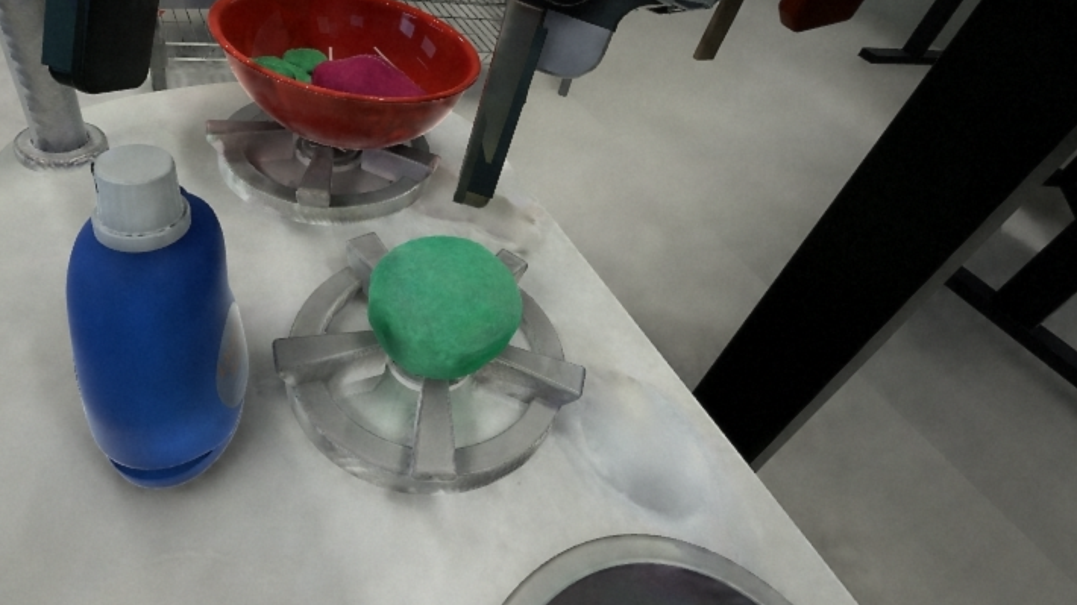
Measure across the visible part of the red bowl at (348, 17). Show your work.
True size ≈ 13.5 cm
Edge pixels: (212, 35), (461, 97)
Apparent size = √((461 − 212)² + (97 − 35)²) = 257 px
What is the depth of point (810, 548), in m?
0.269
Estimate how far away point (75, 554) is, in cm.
20.3
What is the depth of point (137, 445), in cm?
20.0
